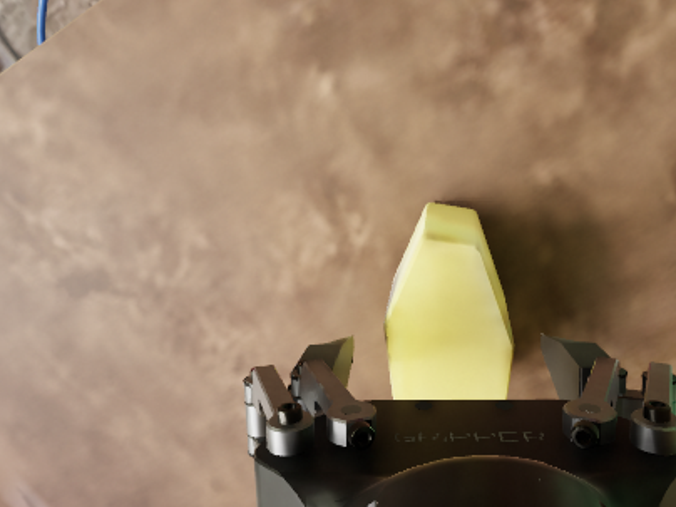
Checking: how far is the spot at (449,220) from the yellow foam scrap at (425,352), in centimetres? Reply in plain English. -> About 5.5 cm apart.
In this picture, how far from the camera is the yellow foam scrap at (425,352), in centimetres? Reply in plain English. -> 21.4 cm, roughly.
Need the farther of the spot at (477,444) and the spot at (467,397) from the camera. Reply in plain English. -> It's the spot at (467,397).
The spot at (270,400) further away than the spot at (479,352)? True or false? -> False.
